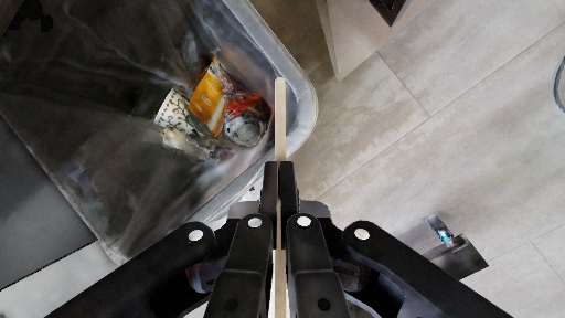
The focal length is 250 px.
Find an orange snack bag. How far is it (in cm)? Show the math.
Position in the image: (202, 105)
Endpoints: (193, 92), (224, 97)
Apparent size = √((224 − 193)² + (97 − 92)²) = 31 px
Real size ≈ 6.5 cm
Depth = focal length × real size / apparent size = 250 × 6.5 / 31 = 52.4 cm
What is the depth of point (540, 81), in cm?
66.8
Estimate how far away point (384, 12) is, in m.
0.233
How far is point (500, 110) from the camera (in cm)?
70.1
